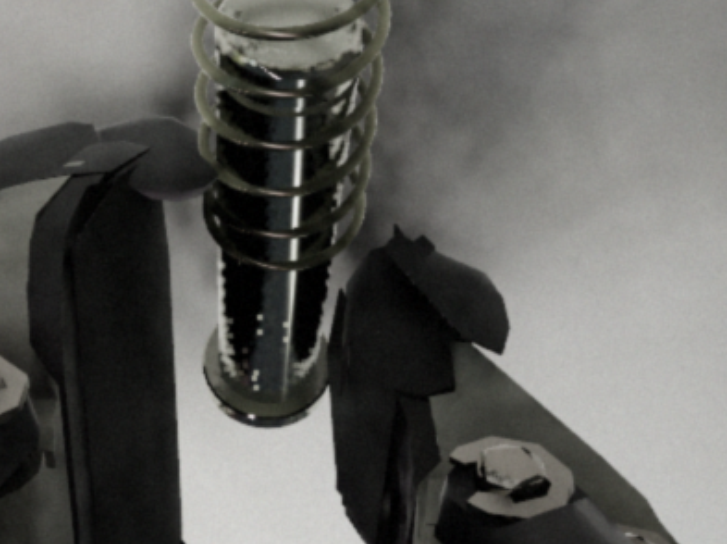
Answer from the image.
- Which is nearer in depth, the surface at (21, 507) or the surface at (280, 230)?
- the surface at (21, 507)
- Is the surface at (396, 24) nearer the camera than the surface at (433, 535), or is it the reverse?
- the surface at (433, 535)
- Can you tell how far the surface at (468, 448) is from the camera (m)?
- 0.079 m
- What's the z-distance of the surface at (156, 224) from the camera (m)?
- 0.098 m
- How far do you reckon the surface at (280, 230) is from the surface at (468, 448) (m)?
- 0.028 m
